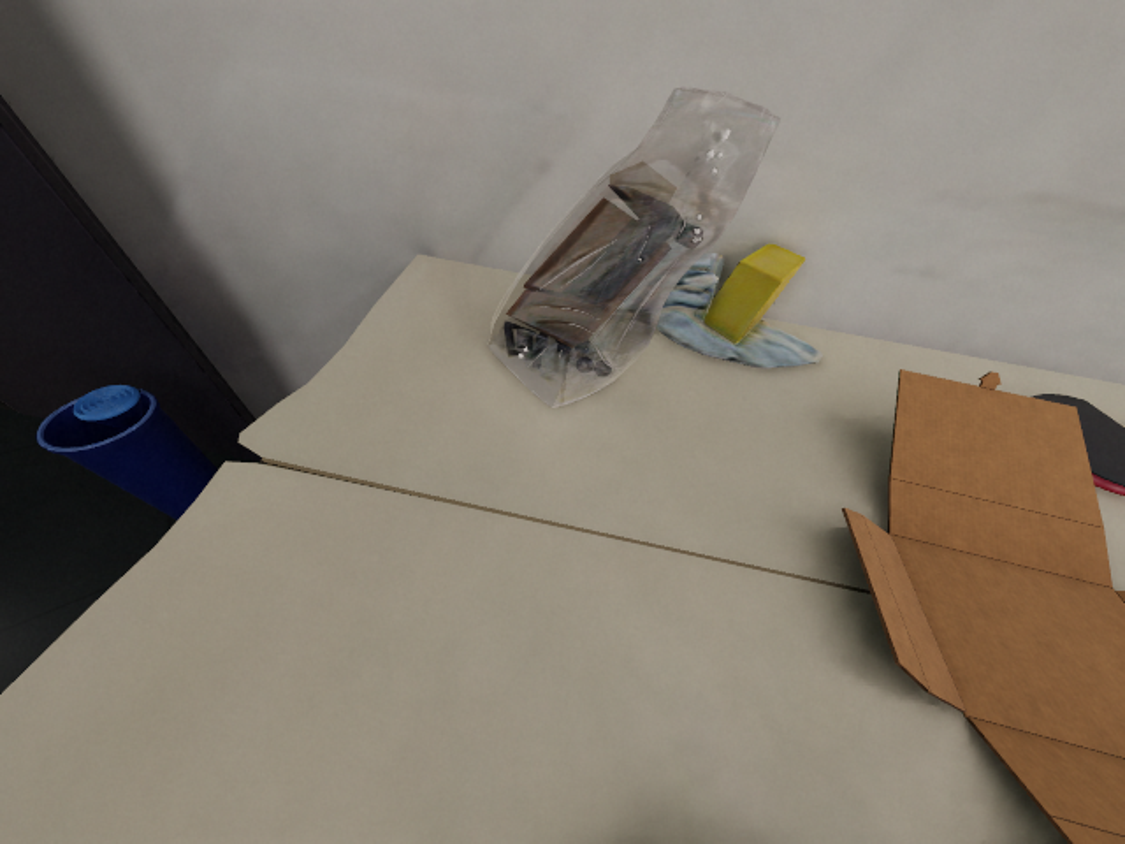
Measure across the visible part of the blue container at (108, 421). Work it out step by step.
Actual size ≈ 20.7 cm
Opposite edges: (110, 481), (156, 397)
Size in the image = √((156 - 110)² + (481 - 397)²) = 96 px
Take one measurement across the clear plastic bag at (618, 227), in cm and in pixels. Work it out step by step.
Actual size ≈ 11.1 cm
Opposite edges: (578, 198), (683, 275)
Size in the image = √((683 - 578)² + (275 - 198)²) = 130 px
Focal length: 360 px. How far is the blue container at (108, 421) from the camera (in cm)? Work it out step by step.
Distance from the camera = focal length · actual size / size in the image = 360 · 20.7 / 96 = 77.6 cm
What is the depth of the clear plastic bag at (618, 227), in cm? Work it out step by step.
Distance from the camera = focal length · actual size / size in the image = 360 · 11.1 / 130 = 30.7 cm
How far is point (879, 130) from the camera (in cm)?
39.3
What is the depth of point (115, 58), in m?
0.454
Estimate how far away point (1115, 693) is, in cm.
25.6
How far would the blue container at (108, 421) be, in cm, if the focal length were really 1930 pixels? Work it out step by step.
Distance from the camera = focal length · actual size / size in the image = 1930 · 20.7 / 96 = 416.2 cm
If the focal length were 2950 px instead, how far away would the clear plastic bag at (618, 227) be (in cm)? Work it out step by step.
Distance from the camera = focal length · actual size / size in the image = 2950 · 11.1 / 130 = 251.9 cm
